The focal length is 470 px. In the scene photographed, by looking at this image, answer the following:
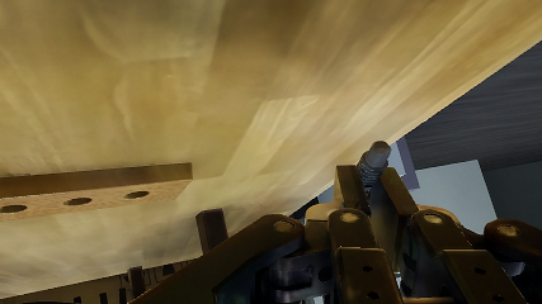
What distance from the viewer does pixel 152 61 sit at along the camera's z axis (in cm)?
14.9

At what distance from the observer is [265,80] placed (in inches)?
7.13

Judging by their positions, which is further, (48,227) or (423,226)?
(48,227)

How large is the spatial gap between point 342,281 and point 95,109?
0.12m

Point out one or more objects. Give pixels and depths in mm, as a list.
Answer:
- wooden block (32, 204): 230 mm

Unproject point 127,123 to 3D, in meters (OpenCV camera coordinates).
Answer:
(-0.057, -0.011, 0.190)

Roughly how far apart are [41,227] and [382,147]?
27.0 cm

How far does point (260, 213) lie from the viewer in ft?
1.60

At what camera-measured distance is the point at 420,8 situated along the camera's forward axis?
15.6cm

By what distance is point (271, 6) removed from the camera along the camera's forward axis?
136 mm

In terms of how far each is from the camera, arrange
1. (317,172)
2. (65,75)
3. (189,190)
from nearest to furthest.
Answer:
(65,75) < (189,190) < (317,172)

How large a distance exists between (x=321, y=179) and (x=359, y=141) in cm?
9.5

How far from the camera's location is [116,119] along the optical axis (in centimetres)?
18.4

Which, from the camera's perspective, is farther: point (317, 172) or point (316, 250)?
point (317, 172)

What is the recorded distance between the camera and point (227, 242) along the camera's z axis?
4.49 inches

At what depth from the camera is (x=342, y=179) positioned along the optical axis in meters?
0.16

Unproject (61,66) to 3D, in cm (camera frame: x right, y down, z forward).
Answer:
(-6.1, -2.5, 14.0)

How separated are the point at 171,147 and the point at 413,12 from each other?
0.417 ft
